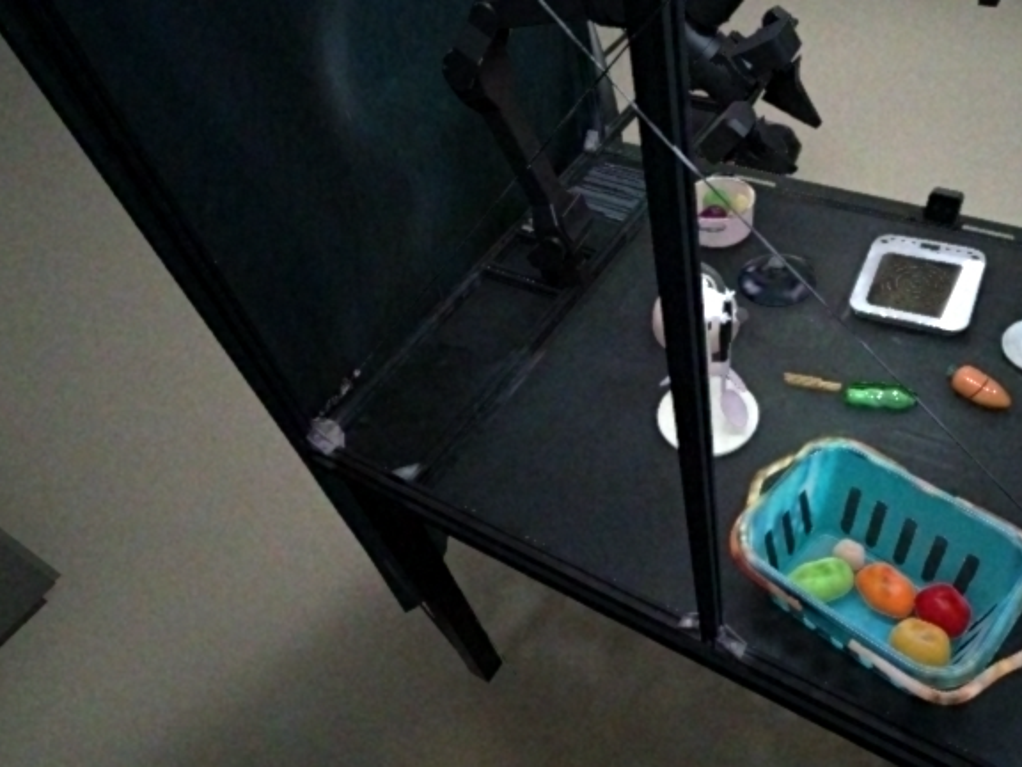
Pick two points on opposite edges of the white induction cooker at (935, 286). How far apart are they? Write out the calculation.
Physical span ≈ 14.9 cm
Edge pixels: (862, 271), (975, 295)
Apparent span = √((975 − 862)² + (295 − 271)²) = 116 px
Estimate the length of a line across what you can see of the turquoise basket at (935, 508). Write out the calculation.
Physical span ≈ 18.4 cm
Edge pixels: (849, 654), (938, 489)
Apparent span = √((938 − 849)² + (654 − 489)²) = 187 px
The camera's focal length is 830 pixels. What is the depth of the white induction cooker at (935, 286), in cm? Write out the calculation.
Depth = focal length × physical span / apparent span = 830 × 14.9 / 116 = 106.6 cm
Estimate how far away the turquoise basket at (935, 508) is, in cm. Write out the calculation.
Depth = focal length × physical span / apparent span = 830 × 18.4 / 187 = 81.7 cm
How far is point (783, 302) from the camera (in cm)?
117.5
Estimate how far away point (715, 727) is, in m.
1.546
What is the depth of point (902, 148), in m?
2.625
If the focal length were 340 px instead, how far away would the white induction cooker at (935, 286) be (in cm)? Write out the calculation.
Depth = focal length × physical span / apparent span = 340 × 14.9 / 116 = 43.7 cm
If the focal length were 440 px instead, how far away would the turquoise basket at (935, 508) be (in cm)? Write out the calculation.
Depth = focal length × physical span / apparent span = 440 × 18.4 / 187 = 43.3 cm
